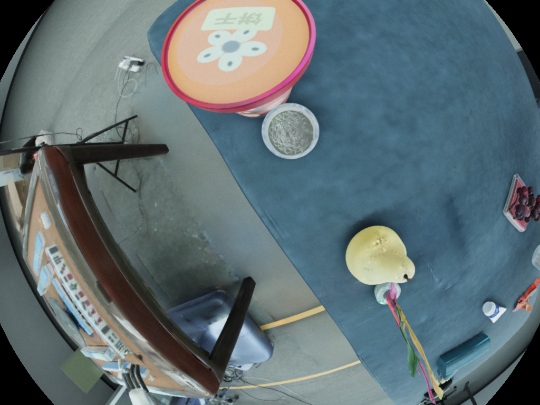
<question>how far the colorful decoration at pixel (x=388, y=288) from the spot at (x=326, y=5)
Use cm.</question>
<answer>43.0</answer>
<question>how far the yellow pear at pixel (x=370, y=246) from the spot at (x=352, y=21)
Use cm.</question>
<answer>30.6</answer>
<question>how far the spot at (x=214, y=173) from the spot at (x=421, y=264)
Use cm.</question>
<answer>98.7</answer>
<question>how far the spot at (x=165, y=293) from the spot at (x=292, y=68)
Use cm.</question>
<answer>163.2</answer>
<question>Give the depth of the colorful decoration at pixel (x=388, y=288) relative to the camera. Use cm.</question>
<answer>24.8</answer>
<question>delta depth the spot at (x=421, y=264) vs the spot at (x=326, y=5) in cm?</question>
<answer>6.5</answer>
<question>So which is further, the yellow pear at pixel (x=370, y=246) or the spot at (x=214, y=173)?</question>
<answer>spot at (x=214, y=173)</answer>
